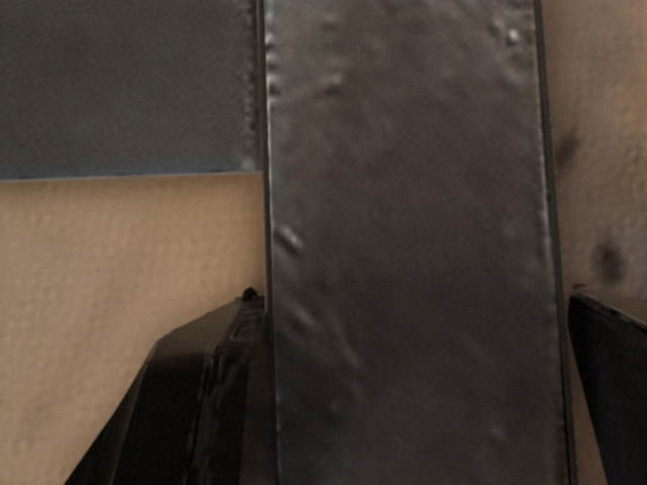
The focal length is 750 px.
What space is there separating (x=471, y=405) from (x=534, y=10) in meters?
0.051

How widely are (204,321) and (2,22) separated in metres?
0.051

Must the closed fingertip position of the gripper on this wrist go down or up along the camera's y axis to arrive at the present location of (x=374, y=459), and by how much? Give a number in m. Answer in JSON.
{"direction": "down", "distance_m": 0.017}

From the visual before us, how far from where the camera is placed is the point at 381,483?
8.9 centimetres

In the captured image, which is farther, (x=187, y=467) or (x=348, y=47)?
(x=348, y=47)

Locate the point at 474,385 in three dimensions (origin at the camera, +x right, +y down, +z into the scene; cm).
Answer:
(1.8, 1.7, 9.1)

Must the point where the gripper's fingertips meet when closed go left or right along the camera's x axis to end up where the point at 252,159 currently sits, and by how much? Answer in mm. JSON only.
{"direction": "left", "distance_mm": 22}

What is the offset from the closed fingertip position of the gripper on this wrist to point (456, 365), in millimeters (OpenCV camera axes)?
(3, 6, -14)

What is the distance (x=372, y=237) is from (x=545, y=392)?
0.028 m

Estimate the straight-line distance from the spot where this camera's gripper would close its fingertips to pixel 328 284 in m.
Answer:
0.018

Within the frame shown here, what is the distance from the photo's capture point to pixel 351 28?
3.79 inches

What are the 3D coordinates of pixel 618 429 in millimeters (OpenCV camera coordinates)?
(34, 21, 85)

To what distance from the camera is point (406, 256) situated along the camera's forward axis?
3.65 inches

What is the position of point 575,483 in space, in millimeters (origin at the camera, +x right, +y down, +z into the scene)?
(30, 29, 90)

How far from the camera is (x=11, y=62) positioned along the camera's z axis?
4.01 inches

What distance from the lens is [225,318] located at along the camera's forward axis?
0.091 metres

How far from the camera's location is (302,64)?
0.096 metres

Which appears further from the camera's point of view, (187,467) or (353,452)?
(353,452)

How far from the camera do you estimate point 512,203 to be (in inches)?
3.69

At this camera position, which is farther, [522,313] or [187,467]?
[522,313]

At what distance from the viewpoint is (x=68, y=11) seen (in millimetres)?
103

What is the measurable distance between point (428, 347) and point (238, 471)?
0.037m

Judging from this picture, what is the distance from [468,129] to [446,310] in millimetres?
23

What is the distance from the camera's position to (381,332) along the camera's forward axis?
0.092 metres
